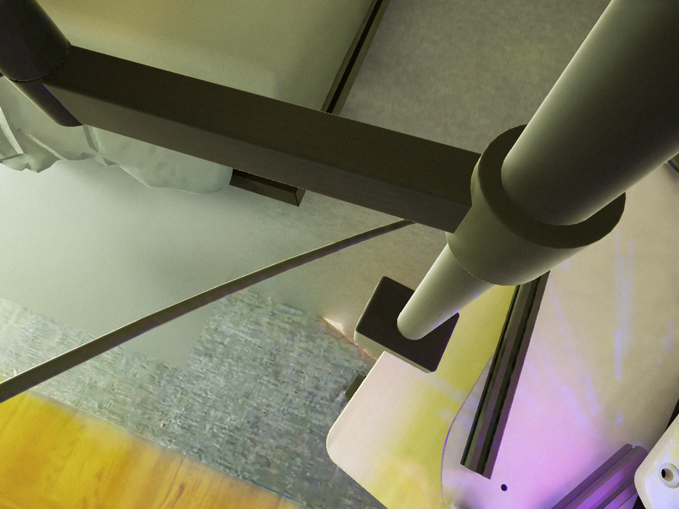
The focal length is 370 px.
* **distance camera to point (503, 148):** 11 cm
* **distance camera to point (385, 166):** 12 cm
* **distance camera to point (488, 392):** 32 cm
* **distance camera to point (330, 73):** 121 cm
* **distance camera to point (500, 250):** 11 cm
* **distance camera to point (380, 193):** 13 cm
* **distance from camera to point (319, 18):** 102 cm
* **dist point (319, 18) to point (503, 148):** 110 cm
